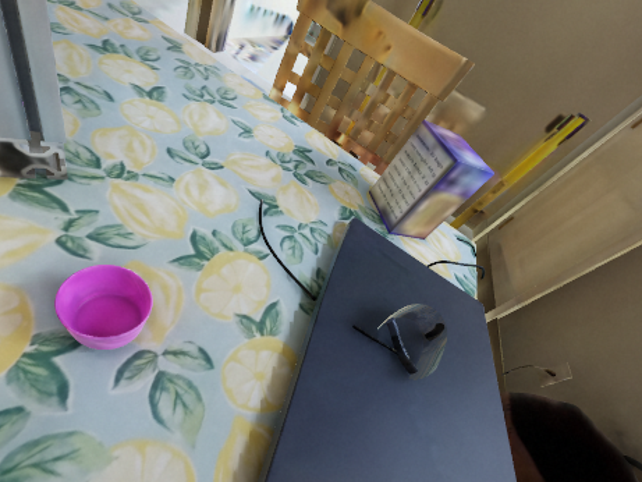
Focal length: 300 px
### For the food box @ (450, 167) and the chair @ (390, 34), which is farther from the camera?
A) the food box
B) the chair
B

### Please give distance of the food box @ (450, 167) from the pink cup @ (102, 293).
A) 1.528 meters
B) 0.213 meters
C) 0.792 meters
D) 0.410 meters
D

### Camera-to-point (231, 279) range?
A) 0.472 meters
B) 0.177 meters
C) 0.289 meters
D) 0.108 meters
C

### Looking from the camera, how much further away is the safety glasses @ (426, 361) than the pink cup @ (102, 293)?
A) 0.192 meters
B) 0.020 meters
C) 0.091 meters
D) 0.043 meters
C

